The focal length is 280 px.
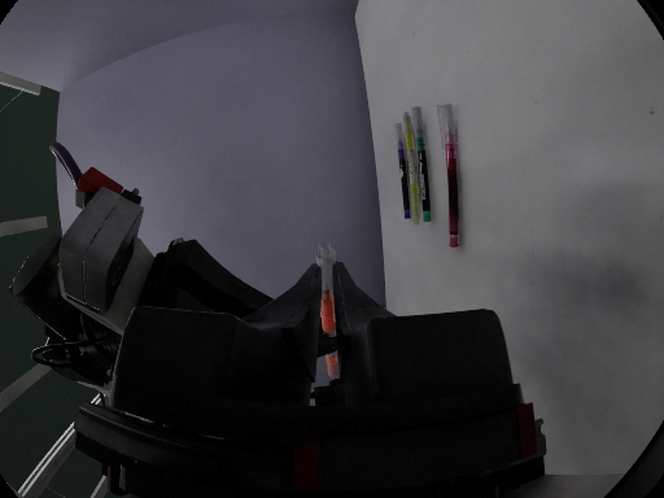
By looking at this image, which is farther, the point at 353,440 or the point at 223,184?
the point at 223,184

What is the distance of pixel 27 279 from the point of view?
0.312 ft

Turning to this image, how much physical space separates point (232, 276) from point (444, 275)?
23.4 cm

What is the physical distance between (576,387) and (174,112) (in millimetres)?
797

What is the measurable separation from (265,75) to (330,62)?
6.07 inches

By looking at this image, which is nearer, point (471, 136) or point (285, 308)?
point (285, 308)

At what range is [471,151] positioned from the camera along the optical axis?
0.210 meters

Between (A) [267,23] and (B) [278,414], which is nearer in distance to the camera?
(B) [278,414]

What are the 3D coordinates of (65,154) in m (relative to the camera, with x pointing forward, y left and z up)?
(0.101, 0.156, 0.055)

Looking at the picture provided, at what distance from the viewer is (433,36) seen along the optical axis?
0.216m

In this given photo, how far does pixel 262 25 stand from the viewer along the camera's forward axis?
51.0cm

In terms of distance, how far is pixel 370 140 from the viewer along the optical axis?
0.589 meters

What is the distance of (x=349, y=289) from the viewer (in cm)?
10.2

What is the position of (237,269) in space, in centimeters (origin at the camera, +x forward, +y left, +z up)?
(62.1, 22.0, -4.7)

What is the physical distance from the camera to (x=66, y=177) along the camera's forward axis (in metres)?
0.527

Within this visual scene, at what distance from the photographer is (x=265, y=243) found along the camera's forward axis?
615mm

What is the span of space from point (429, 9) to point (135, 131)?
68.9 cm
